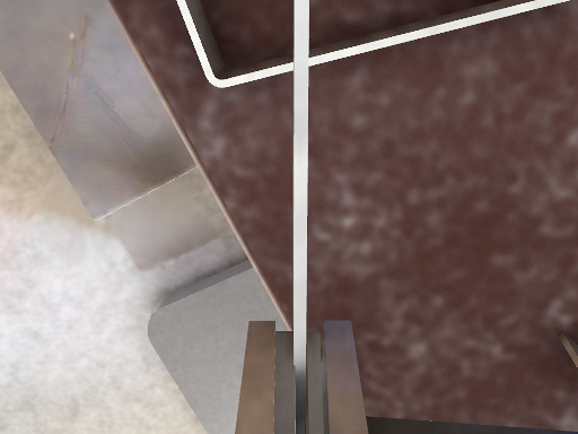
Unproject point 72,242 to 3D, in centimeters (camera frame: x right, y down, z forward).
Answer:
(-20.3, 2.4, 64.8)

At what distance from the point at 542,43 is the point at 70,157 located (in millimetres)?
441

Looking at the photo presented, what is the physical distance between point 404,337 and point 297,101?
0.132 m

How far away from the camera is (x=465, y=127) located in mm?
182

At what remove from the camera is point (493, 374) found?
20.8cm

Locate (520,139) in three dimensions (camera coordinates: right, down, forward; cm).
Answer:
(6.1, -2.0, 18.3)

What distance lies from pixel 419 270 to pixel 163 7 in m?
0.100

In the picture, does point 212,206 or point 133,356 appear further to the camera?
point 133,356

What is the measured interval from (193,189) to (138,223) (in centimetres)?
6.3

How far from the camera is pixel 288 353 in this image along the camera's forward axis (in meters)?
0.103

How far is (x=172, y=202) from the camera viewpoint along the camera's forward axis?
2.063 ft

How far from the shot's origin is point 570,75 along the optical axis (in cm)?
17.6

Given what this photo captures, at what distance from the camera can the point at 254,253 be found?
201mm

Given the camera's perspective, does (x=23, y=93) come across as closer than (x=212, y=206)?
Yes

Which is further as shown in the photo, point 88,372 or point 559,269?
point 88,372

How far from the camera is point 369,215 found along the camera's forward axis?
19.3 centimetres

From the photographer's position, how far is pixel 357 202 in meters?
0.191

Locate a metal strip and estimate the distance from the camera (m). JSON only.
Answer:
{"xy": [419, 28], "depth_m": 0.160}
